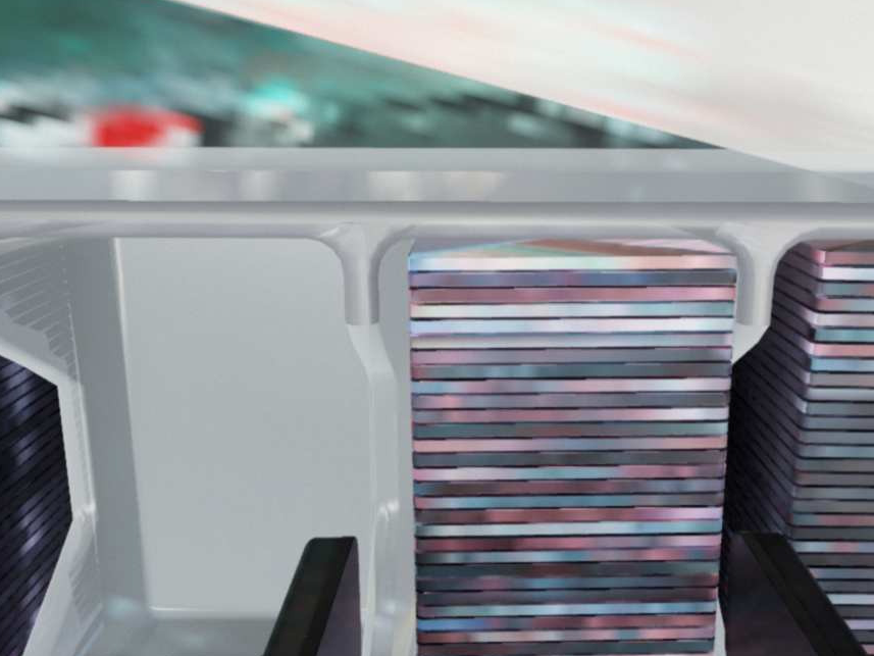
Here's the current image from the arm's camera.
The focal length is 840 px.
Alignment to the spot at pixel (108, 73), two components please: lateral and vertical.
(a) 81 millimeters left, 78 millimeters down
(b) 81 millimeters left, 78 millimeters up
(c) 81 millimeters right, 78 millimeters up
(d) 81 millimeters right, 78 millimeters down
b
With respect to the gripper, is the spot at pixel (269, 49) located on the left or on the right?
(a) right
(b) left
b
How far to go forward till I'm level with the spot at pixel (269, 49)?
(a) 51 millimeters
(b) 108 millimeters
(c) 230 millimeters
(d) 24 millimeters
a
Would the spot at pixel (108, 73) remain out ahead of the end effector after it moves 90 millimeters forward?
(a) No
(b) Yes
a
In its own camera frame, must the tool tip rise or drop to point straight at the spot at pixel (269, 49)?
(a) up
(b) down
a
